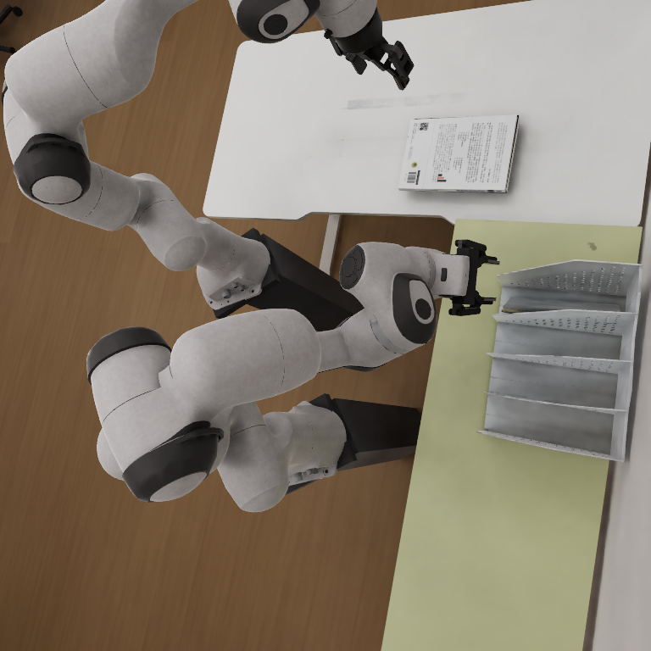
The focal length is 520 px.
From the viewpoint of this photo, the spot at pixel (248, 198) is 1.56 metres away.
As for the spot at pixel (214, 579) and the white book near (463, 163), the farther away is the spot at pixel (214, 579).
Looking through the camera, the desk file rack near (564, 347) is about 1.11 metres away.
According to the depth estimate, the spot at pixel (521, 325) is 1.16 metres from the camera.
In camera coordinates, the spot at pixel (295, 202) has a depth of 1.49 metres.
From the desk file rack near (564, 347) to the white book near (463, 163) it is 0.49 metres.
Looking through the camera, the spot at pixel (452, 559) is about 1.15 metres away.
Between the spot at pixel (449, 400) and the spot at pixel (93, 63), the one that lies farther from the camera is the spot at pixel (449, 400).
